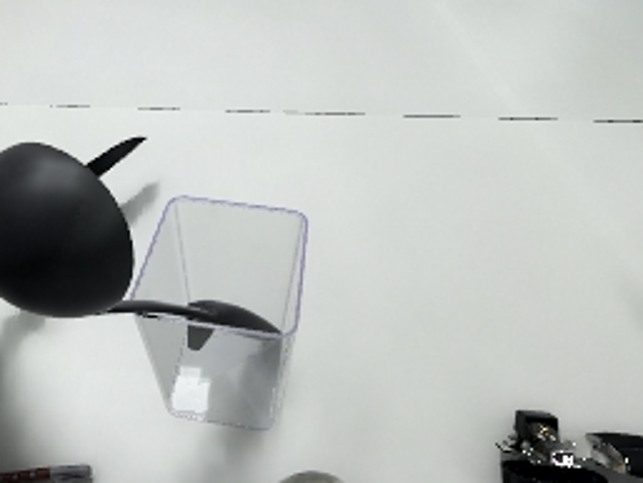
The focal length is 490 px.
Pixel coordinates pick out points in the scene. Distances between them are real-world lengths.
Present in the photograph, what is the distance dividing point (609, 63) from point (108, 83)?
2.780 ft

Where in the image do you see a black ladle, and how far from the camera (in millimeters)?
[23,221], 177 millimeters

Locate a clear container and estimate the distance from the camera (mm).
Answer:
(198, 256), 397 mm

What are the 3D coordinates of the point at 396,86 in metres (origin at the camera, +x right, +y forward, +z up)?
(0.113, 0.788, 0.251)

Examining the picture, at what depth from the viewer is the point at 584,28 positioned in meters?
0.99

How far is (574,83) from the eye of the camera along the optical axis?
84.8cm

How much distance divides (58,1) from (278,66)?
491mm

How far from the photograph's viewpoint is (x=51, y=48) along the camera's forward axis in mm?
751

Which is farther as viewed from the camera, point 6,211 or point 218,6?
point 218,6

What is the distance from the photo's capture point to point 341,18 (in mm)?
928

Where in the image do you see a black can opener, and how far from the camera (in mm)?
[554, 451], 401 mm

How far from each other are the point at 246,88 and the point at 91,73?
254mm

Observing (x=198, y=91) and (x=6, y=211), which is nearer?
(x=6, y=211)

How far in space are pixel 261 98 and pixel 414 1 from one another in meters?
0.49

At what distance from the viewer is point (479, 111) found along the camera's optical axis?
0.77m

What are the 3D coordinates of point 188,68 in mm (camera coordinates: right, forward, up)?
(-222, 757, 286)

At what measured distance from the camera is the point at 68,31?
79.4cm

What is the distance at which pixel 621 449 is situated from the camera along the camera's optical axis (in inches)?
16.64

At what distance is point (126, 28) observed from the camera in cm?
82.1

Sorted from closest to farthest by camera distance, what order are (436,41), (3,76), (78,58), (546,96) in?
1. (3,76)
2. (78,58)
3. (546,96)
4. (436,41)
